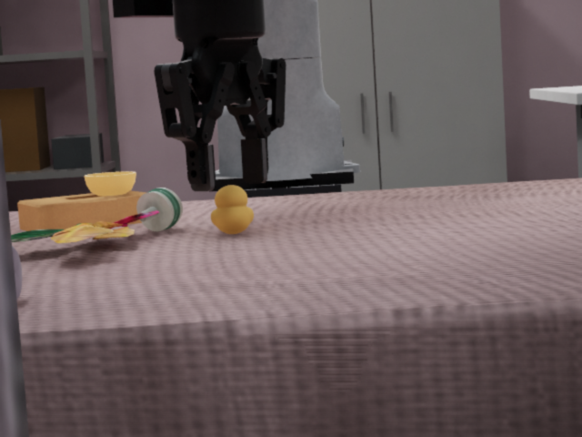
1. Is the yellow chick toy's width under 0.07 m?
yes
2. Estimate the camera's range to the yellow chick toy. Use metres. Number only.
1.111
